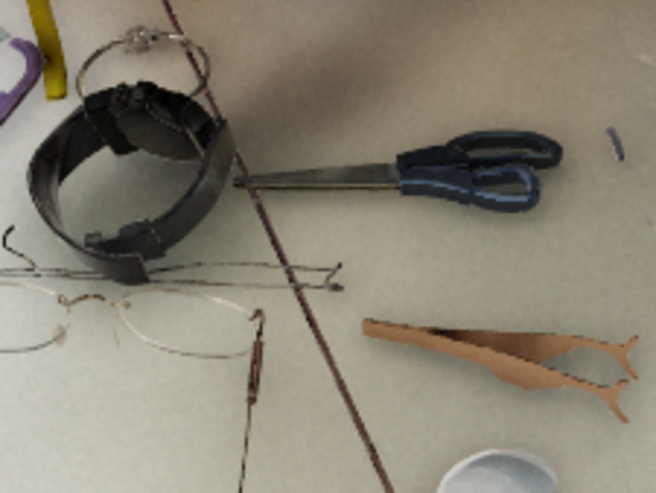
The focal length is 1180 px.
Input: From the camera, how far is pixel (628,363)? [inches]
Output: I'd estimate 16.8 in.
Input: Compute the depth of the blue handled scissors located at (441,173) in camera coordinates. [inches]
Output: Its depth is about 19.9 in.
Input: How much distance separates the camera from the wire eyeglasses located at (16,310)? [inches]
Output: 17.6 in or so.
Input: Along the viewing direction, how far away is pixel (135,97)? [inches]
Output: Its depth is about 19.4 in.
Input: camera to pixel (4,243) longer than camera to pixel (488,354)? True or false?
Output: True.
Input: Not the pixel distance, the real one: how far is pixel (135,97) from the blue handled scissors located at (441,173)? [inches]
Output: That's roughly 5.3 in.
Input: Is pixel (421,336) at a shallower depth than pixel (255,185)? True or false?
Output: True.
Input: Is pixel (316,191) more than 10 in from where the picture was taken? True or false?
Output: True.
